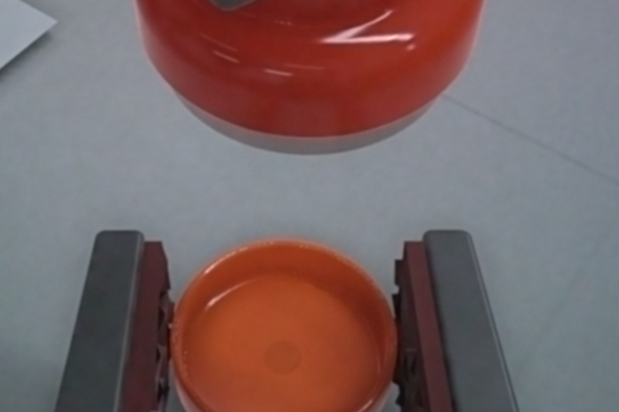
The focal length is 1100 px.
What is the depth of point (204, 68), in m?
0.073
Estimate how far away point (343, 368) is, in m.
0.126
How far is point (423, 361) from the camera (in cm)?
10.8
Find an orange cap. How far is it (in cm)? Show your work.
Location: (301, 345)
Edges: (170, 352), (396, 352)
Size in pixels = 396 - 170 = 226 px
Physical size ≈ 2.5 cm
Distance from the camera = focal length * physical size / size in pixels = 1100 * 2.5 / 226 = 12.2 cm
